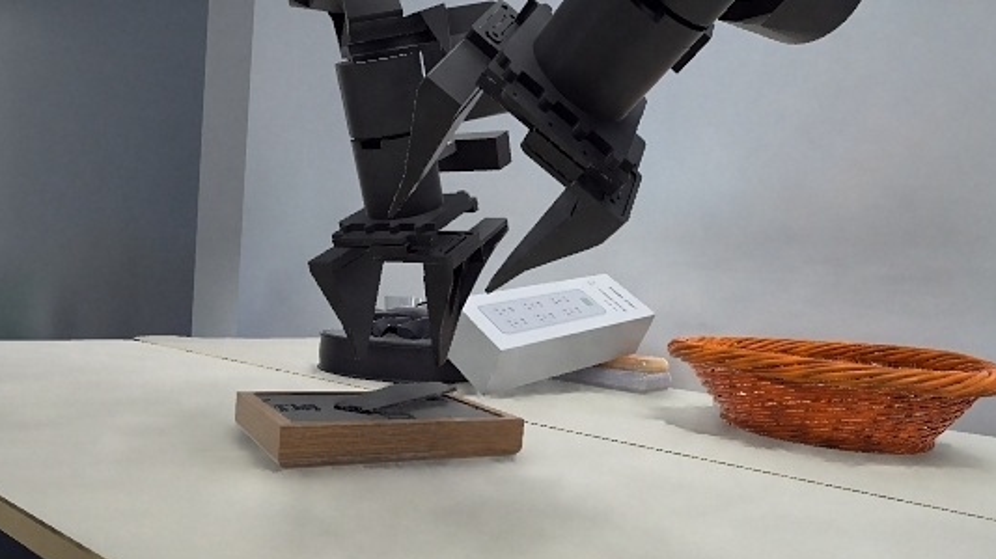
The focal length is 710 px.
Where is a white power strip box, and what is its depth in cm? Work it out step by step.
Pixel: (605, 310)
Edge pixels: (538, 285), (562, 374)
Size in the image = √((562 − 538)² + (374 − 285)²) = 92 px
Actual size ≈ 11.2 cm
Distance = focal length × actual size ÷ size in the image = 710 × 11.2 ÷ 92 = 86.4 cm
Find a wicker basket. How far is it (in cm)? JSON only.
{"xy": [804, 360], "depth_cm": 58.4}
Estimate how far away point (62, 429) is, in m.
0.479
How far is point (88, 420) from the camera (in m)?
0.513
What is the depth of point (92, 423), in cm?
50.2
